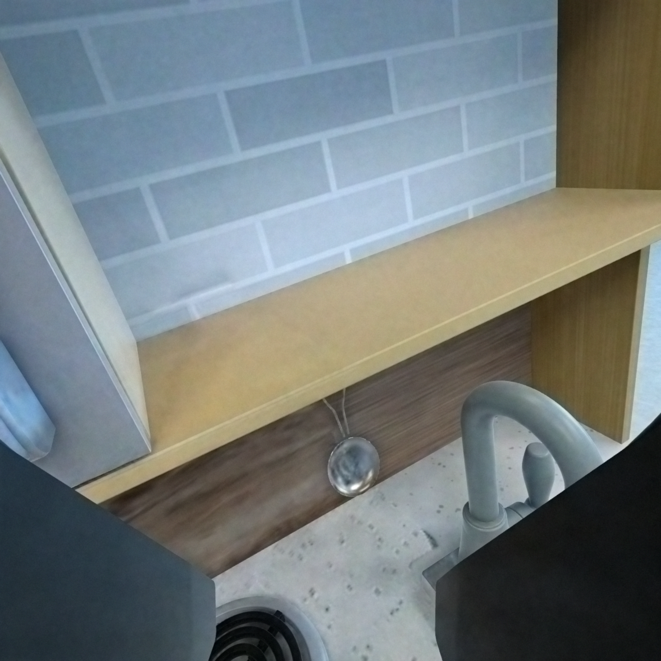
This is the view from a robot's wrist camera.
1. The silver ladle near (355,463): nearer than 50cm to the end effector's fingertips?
yes
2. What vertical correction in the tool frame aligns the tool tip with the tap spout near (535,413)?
0.6cm up
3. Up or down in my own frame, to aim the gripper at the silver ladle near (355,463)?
down
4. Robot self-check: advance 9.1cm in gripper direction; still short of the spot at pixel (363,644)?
yes
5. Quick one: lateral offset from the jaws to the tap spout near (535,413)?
10.0cm right
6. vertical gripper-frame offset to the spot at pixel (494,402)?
0.7cm up
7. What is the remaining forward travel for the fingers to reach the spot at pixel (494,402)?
around 14.3cm
